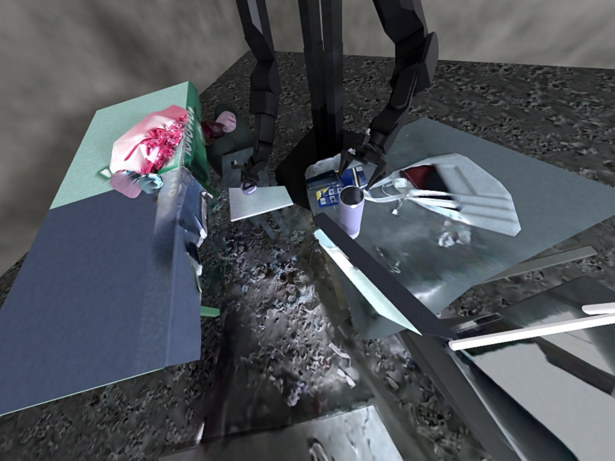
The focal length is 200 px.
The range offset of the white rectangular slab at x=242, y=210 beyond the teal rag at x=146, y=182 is 0.33 m.
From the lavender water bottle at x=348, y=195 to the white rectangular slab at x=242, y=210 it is 0.63 m.
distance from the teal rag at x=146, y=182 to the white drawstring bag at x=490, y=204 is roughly 1.15 m
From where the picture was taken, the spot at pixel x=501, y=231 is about 0.60 m away.
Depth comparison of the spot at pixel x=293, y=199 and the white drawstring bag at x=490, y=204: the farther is the spot at pixel x=293, y=199.
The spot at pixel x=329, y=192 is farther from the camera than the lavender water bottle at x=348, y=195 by 0.22 m.
